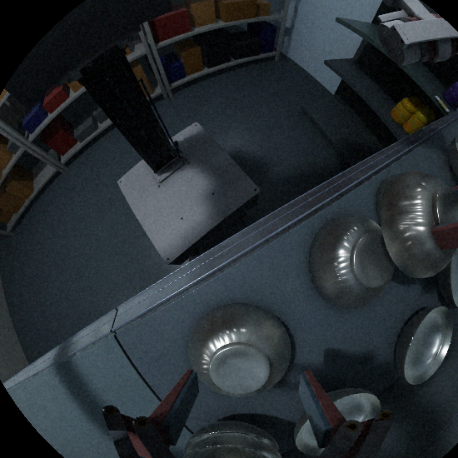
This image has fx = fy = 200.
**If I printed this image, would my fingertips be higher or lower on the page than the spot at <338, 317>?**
lower

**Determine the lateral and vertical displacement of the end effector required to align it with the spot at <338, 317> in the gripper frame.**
right: 10.8 cm, up: 2.0 cm

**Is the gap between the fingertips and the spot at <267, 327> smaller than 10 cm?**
yes

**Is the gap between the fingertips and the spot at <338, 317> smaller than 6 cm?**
no

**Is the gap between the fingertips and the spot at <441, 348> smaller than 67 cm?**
yes

